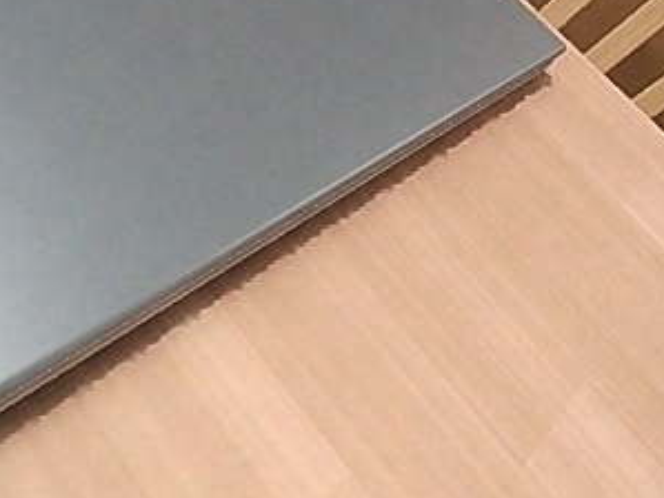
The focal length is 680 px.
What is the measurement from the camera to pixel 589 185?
0.29m

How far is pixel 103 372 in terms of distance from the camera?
0.474 ft

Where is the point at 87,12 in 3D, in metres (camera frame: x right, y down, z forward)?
(-0.067, -0.065, 0.174)

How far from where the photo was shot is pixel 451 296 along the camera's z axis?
21.6 cm

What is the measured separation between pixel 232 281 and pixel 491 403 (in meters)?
0.08

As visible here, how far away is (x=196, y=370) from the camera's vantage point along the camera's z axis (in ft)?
0.52

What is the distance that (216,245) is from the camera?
158mm

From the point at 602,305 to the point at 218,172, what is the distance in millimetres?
146

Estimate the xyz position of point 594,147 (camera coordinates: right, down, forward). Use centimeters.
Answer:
(9.9, -4.1, 30.5)

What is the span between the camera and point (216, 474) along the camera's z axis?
0.15 meters

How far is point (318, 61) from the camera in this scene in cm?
21.5

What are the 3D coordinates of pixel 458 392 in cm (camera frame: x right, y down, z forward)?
(3.1, 3.9, 19.8)

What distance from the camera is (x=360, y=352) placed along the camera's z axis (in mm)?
187

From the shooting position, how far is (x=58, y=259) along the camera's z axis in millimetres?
134
